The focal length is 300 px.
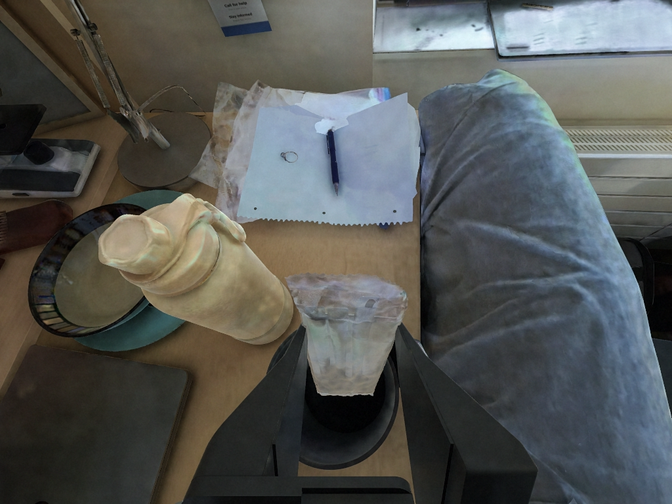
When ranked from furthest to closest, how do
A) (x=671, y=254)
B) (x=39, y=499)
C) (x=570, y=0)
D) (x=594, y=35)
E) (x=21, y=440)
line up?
1. (x=671, y=254)
2. (x=570, y=0)
3. (x=594, y=35)
4. (x=21, y=440)
5. (x=39, y=499)

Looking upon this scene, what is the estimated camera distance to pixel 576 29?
0.57 metres

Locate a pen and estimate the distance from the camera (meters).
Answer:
(333,167), 0.489 meters

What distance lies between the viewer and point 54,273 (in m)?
0.45

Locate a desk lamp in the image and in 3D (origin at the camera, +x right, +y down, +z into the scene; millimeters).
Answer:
(151, 151), at (-335, -182, 549)

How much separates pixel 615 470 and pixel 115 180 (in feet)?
2.50

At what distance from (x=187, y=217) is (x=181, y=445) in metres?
0.32

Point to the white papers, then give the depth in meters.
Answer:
(308,195), 0.486 meters

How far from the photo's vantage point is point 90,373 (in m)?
0.41

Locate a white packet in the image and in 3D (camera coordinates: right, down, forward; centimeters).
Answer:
(359, 317), at (1.1, 3.1, 14.0)

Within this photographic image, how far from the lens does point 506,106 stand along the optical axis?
1.123 feet

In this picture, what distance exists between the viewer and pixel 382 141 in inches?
19.06

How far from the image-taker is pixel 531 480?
85 mm

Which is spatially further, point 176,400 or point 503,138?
point 176,400

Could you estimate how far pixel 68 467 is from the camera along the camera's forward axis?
0.36m

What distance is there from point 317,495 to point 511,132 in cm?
36.6

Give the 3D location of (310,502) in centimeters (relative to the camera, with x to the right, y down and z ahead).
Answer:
(-0.7, 6.4, 7.7)

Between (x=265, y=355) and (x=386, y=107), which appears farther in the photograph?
(x=386, y=107)

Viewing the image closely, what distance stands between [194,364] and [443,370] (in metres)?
0.33

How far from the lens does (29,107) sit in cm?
47.2

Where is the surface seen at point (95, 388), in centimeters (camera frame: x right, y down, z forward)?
(-31.8, 18.0, 39.9)
